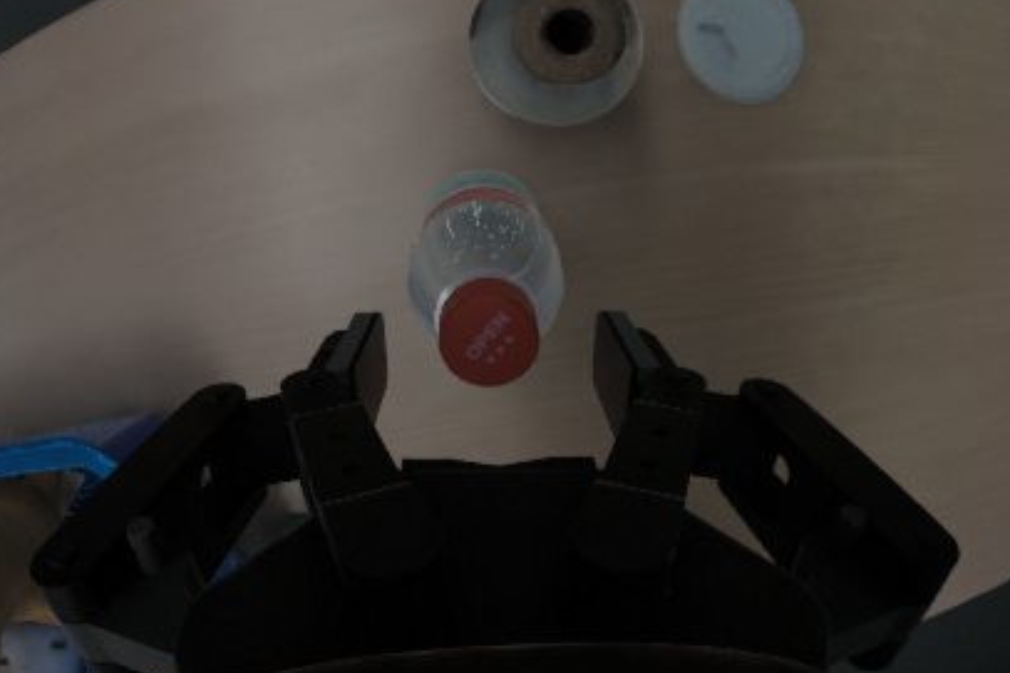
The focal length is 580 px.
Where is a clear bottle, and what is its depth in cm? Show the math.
Position in the image: (460, 224)
Edges: (409, 258), (558, 250)
Size in pixels = √((558 − 409)² + (258 − 250)²) = 149 px
Physical size ≈ 5.1 cm
Distance = focal length × physical size ÷ size in pixels = 580 × 5.1 ÷ 149 = 19.9 cm
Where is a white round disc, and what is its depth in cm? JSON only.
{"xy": [735, 63], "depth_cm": 26.9}
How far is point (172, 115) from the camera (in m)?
0.268
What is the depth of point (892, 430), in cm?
38.7
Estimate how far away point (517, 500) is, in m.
0.081
